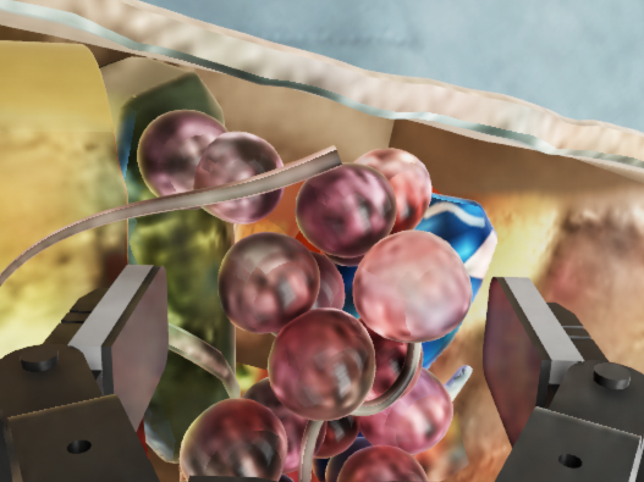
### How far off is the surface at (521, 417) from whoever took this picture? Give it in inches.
5.0 in

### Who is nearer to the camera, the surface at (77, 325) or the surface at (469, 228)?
the surface at (77, 325)

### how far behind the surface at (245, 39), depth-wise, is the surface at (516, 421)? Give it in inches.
1.3 in

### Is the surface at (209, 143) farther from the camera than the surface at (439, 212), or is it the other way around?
the surface at (439, 212)

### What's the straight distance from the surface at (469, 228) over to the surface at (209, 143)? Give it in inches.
3.5 in

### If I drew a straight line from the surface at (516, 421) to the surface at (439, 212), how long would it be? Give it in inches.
3.3 in

